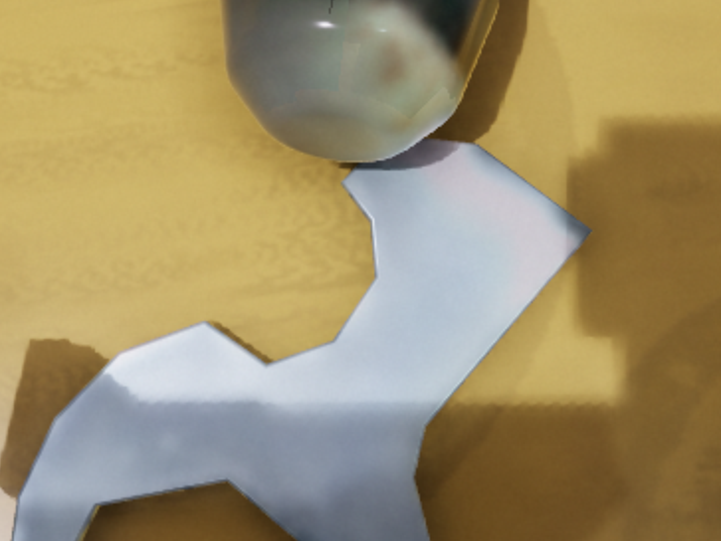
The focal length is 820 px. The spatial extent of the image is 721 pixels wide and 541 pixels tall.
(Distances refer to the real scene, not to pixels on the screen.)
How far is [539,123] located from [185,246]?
51 millimetres

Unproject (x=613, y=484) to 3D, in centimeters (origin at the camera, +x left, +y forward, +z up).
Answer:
(-3.1, 10.3, -2.6)

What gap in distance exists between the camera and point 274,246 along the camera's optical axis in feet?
0.35

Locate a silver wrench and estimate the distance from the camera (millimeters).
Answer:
(266, 429), 99 millimeters

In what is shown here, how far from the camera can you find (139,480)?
3.80 inches

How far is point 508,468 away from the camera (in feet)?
0.34

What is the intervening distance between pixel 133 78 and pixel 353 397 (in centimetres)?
5.3

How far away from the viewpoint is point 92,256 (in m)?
0.10

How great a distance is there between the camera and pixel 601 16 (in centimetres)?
11.6

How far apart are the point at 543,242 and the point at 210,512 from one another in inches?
2.11

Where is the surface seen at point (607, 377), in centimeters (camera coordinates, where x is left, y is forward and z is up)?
(-3.1, 10.5, -1.4)

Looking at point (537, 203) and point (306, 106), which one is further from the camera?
point (537, 203)

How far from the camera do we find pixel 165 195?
10.7cm

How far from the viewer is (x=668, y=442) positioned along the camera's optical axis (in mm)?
104

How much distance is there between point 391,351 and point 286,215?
2.3cm

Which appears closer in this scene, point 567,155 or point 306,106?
point 306,106

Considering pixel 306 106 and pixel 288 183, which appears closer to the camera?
pixel 306 106

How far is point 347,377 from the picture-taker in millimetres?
101
